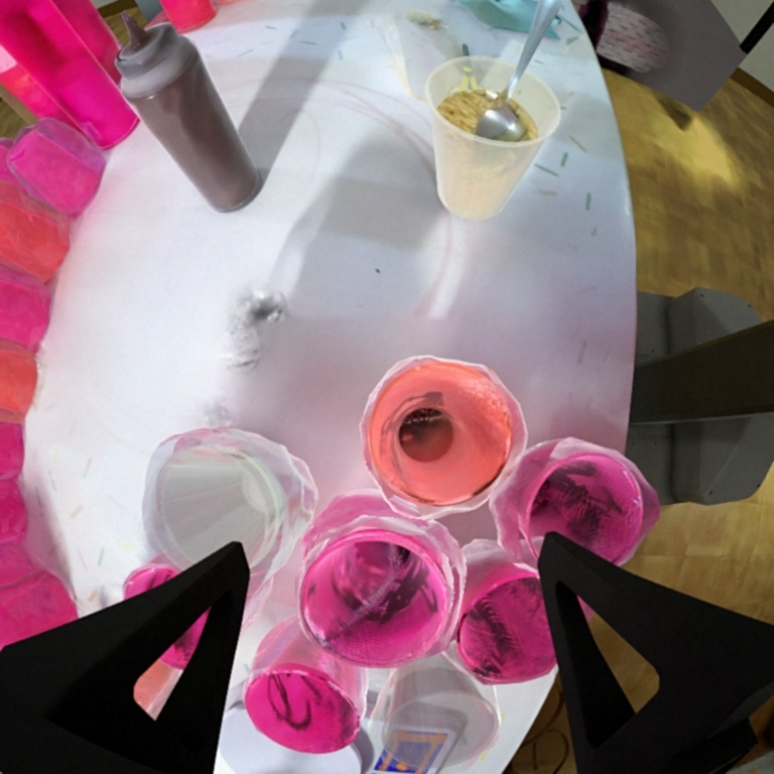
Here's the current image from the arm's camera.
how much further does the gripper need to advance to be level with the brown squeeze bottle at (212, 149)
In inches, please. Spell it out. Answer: Nine inches
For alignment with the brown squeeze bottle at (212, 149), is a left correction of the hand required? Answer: Yes
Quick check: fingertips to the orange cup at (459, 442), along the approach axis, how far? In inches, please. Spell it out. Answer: Seven inches
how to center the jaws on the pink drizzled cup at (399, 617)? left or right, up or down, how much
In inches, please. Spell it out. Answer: Right zero inches / down five inches
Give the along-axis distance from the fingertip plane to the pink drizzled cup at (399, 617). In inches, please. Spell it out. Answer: Three inches
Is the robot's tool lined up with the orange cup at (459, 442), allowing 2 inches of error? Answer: No
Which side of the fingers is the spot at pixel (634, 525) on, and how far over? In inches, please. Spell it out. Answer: Right six inches
